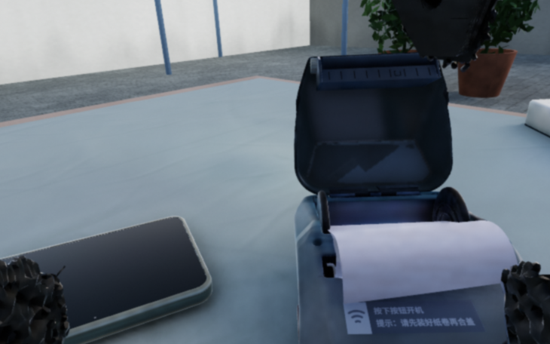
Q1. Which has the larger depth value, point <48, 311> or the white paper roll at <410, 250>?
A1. the white paper roll at <410, 250>

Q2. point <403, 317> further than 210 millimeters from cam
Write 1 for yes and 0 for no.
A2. 0

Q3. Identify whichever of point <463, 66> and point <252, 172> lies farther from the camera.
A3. point <252, 172>

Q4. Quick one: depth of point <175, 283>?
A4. approximately 180 millimeters

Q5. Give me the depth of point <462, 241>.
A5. approximately 123 millimeters

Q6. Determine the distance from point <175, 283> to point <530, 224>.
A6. approximately 220 millimeters

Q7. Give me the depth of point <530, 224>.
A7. approximately 233 millimeters

